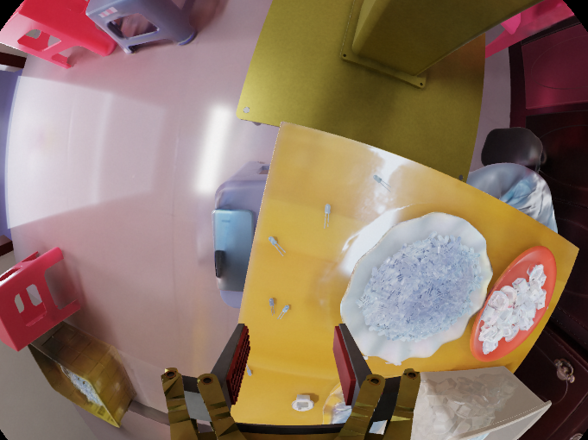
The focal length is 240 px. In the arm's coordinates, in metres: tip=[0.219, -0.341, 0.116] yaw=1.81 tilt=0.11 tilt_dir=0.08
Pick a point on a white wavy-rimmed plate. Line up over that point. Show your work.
White wavy-rimmed plate: pixel (401, 231)
Spot straight below the gripper: (293, 277)
Offset right in the image ~ 0.103 m
Offset up in the image ~ 0.057 m
Image right, in the arm's axes = (cos(yaw), sin(yaw)) = (cos(1.81), sin(1.81)) = (-0.237, 0.972)
Image up, in the arm's axes = (-sin(yaw), cos(yaw)) = (-0.972, -0.237)
Move = offset right * image right + offset up * image up = 0.103 * (-0.237, 0.972) + 0.057 * (-0.972, -0.237) = (-0.080, 0.087) m
Target = tip + move = (0.219, -0.341) + (-0.080, 0.087) = (0.139, -0.254) m
Distance to move = sqrt((-0.080)**2 + 0.087**2) = 0.118 m
Lined up before moving (within 0.02 m)? 0.118 >= 0.02, so no
